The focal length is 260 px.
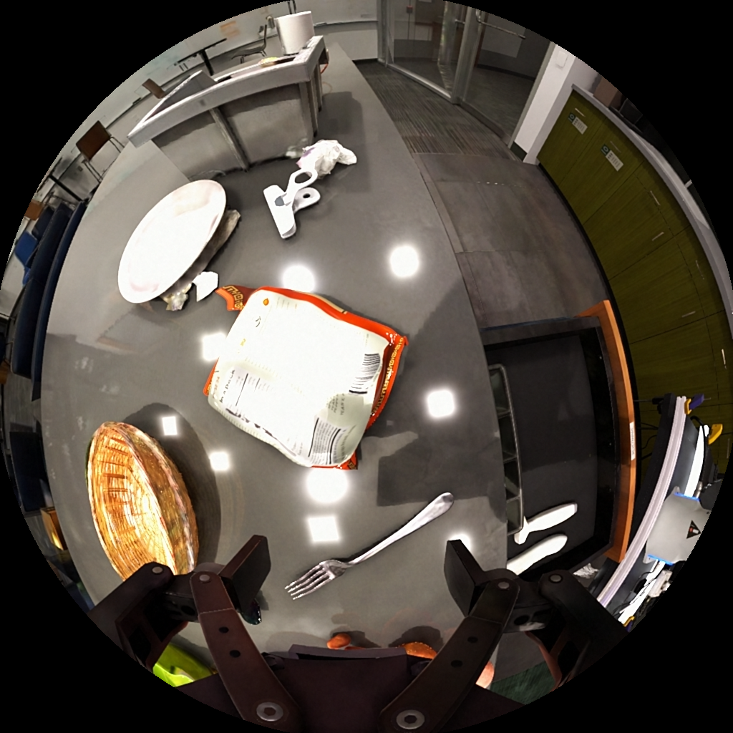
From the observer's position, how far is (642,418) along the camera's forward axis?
3.126ft

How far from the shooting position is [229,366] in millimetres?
209

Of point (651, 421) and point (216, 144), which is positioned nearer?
point (216, 144)

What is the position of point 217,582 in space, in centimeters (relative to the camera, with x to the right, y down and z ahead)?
(-4.9, 7.2, 5.4)

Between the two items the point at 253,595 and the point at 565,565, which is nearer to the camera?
the point at 253,595

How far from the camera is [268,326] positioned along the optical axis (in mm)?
218

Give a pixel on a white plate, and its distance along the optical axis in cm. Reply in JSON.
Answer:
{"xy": [185, 215], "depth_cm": 28.8}

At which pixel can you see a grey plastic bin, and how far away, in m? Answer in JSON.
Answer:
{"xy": [255, 134], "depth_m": 0.241}

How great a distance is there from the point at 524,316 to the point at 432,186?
39.28 inches

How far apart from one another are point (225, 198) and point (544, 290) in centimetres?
156.9

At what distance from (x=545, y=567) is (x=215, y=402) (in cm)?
58.0

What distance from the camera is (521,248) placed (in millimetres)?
1257

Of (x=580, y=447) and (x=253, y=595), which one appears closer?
(x=253, y=595)

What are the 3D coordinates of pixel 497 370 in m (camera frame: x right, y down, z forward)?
(0.180, 0.005, 0.325)

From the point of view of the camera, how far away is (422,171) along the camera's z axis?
4.509 ft

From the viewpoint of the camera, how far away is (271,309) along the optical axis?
21.8 centimetres

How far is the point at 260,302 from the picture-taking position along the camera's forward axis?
0.714ft

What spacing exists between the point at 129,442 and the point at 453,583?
0.908ft

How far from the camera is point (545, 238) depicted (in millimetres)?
1270
